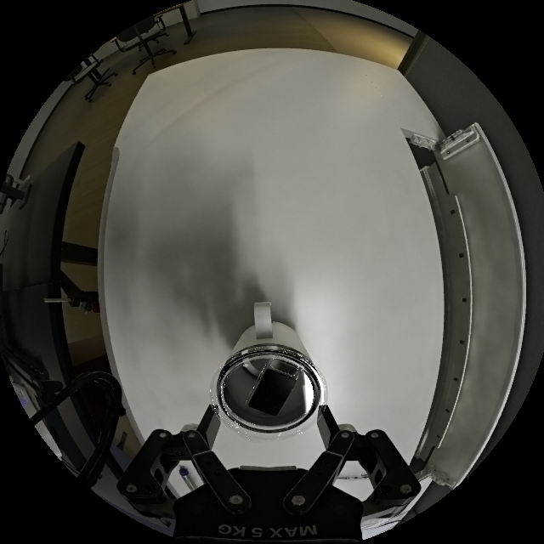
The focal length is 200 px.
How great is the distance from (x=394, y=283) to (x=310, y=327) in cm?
13.5

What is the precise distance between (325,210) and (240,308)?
0.550 ft

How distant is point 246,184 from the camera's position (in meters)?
0.245

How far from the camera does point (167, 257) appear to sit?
0.783 feet

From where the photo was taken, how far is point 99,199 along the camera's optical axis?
3.266ft

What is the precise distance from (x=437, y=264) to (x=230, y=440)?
17.14 inches

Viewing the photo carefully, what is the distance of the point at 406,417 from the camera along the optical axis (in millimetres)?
222

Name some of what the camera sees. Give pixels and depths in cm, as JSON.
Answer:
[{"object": "cable tray flip lid", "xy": [484, 212], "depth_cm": 20.8}]

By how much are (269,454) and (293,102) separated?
604mm

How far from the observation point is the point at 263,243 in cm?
24.0

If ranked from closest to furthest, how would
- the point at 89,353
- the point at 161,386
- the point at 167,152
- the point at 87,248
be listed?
the point at 161,386, the point at 167,152, the point at 89,353, the point at 87,248

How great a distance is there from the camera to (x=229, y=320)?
234 mm

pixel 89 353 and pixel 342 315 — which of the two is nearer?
pixel 342 315

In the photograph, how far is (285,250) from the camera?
23.9 cm

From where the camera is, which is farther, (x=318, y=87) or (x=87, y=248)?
(x=87, y=248)

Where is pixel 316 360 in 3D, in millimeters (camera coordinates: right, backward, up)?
(58, -231, -115)

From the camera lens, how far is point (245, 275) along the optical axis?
0.779ft

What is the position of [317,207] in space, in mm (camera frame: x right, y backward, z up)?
(60, -243, 84)
